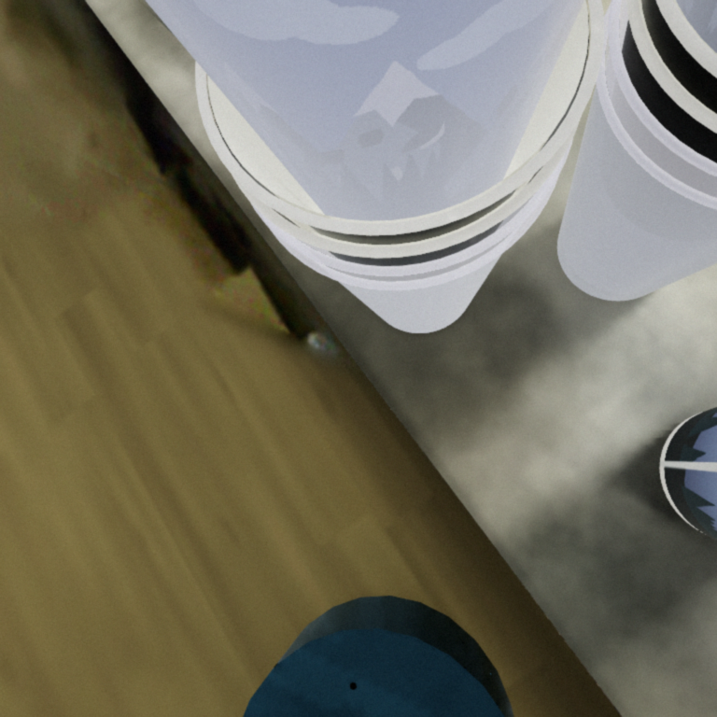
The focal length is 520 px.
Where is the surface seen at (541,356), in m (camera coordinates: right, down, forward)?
(0.093, -0.001, 0.266)

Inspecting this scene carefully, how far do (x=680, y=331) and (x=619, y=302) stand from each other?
0.031 metres

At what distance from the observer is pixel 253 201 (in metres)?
0.126

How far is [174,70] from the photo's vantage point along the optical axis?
332 millimetres

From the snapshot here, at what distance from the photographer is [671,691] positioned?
23.3 centimetres

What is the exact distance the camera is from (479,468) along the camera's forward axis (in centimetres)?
26.2

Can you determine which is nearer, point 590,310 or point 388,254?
point 388,254

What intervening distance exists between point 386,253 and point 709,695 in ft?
0.834

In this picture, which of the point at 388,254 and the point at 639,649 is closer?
the point at 388,254

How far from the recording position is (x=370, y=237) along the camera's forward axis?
0.122 metres

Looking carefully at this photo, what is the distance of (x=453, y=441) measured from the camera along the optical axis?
0.873 feet

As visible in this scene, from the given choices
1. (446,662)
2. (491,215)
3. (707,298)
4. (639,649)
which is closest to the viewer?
(491,215)

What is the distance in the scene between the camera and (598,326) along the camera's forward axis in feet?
0.865

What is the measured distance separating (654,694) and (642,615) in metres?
0.033

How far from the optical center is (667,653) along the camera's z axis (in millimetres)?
235

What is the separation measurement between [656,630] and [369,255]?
0.232 m

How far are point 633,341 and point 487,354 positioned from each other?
0.234ft

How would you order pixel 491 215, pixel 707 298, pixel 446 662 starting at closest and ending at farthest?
1. pixel 491 215
2. pixel 707 298
3. pixel 446 662

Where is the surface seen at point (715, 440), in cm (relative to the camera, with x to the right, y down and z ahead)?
(13.1, 3.0, 19.0)

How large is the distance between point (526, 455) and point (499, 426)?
0.019 meters

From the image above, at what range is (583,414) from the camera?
0.847 feet

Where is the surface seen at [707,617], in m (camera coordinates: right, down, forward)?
(0.158, 0.117, 0.235)

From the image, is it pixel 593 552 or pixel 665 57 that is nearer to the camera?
pixel 665 57
